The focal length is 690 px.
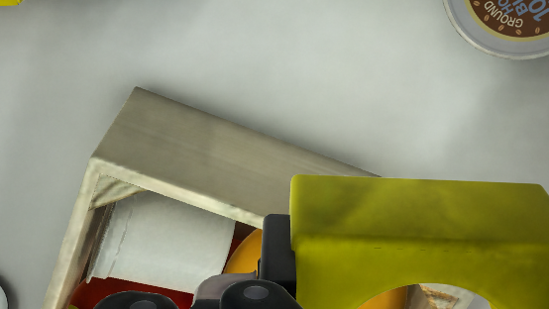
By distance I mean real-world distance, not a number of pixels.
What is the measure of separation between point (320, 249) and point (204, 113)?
0.444 feet

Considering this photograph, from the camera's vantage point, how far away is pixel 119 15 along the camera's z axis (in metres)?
0.250

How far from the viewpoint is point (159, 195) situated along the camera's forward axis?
9.61 inches

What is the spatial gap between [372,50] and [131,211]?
0.104 meters

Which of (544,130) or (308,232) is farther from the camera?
(544,130)

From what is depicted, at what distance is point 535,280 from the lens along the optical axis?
14.0cm

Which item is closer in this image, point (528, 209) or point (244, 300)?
point (244, 300)

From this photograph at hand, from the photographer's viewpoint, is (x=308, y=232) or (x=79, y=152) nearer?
(x=308, y=232)

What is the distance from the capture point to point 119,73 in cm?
26.0

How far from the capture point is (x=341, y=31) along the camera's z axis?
250 mm

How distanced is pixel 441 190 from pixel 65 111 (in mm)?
164

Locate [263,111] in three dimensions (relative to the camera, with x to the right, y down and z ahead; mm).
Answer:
(-4, -17, 265)

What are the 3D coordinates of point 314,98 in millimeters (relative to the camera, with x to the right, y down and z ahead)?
(15, -21, 262)

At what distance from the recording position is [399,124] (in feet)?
0.870

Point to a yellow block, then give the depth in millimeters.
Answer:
(522, 272), 139 millimeters

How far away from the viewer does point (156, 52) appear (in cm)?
25.6

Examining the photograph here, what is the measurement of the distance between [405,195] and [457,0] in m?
0.074

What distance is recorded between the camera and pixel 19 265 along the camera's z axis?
301 millimetres
